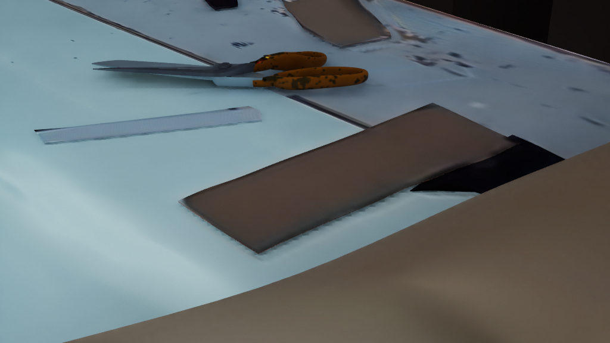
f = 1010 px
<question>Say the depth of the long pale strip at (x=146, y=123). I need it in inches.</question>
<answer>38.5 in</answer>
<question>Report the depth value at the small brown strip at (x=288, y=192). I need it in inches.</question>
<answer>34.3 in</answer>
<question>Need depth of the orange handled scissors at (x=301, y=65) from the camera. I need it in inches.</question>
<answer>42.5 in</answer>
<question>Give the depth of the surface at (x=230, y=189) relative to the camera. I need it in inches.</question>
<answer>34.4 in</answer>
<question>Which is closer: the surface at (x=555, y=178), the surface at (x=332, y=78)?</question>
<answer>the surface at (x=555, y=178)</answer>
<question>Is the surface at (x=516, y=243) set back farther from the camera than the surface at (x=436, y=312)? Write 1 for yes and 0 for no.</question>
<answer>1</answer>
